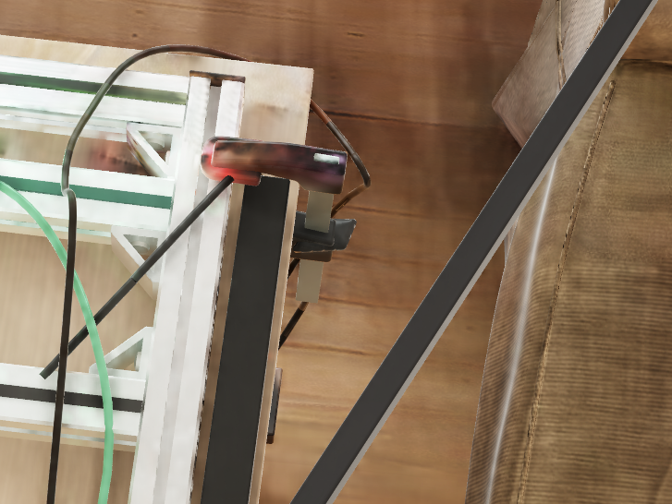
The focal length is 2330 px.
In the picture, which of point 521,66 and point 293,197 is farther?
point 521,66

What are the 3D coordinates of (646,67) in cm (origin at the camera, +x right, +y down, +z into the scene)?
(25.6, -15.2, 192.2)

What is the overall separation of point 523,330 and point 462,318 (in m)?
0.481

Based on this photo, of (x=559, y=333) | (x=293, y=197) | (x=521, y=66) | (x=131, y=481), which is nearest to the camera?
(x=131, y=481)

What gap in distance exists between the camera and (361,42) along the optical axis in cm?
246.1

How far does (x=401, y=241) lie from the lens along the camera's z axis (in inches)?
93.34

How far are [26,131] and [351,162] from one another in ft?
2.745

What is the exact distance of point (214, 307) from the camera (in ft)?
4.978

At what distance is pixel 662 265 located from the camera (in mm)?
1848

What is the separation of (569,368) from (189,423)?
0.435 m

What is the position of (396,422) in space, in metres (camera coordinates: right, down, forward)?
(0.059, 0.168, 2.292)

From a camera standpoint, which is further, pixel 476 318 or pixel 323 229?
pixel 476 318

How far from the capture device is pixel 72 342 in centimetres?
149.3

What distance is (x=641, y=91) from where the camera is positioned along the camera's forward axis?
1.912 meters

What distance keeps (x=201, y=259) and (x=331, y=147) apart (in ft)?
2.929

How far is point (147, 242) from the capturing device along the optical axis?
1542mm

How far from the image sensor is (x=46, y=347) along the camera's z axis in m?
1.537

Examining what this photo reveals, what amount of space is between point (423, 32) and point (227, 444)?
1062 millimetres

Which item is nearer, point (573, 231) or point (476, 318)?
point (573, 231)

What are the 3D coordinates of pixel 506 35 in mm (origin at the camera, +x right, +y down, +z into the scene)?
(180, -230, 2475)

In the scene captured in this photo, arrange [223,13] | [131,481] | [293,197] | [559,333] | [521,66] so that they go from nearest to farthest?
1. [131,481]
2. [293,197]
3. [559,333]
4. [521,66]
5. [223,13]

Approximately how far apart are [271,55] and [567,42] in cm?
44.6

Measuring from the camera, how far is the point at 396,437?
7.499ft
